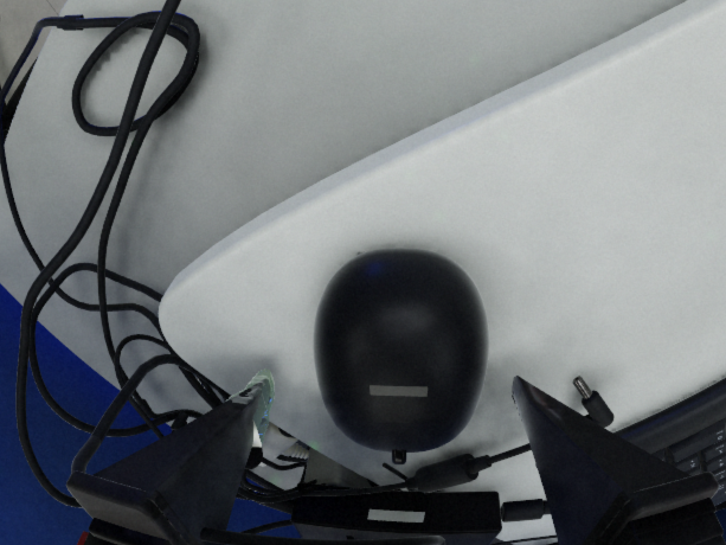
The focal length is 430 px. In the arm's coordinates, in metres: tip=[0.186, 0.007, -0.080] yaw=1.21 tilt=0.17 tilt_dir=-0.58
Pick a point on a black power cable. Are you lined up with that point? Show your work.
Black power cable: at (432, 474)
Going straight down, the gripper lands at: (392, 348)
Gap right in the picture: about 0.020 m
Gap up in the picture: about -0.092 m
Picture right, in the arm's axes = (cos(yaw), sin(yaw)) = (cos(1.21), sin(1.21)) = (0.353, 0.936)
Picture up, in the arm's axes = (-sin(yaw), cos(yaw)) = (-0.936, 0.353)
Move = gap right * picture right + gap up * picture up = 0.020 * (0.353, 0.936) + (-0.092) * (-0.936, 0.353) = (0.093, -0.014) m
New position = tip + move = (0.186, 0.007) + (0.093, -0.014) = (0.279, -0.007) m
Length of the move = sqrt(0.093^2 + (-0.014)^2) = 0.094 m
Lined up (within 0.02 m)? 0.094 >= 0.02, so no
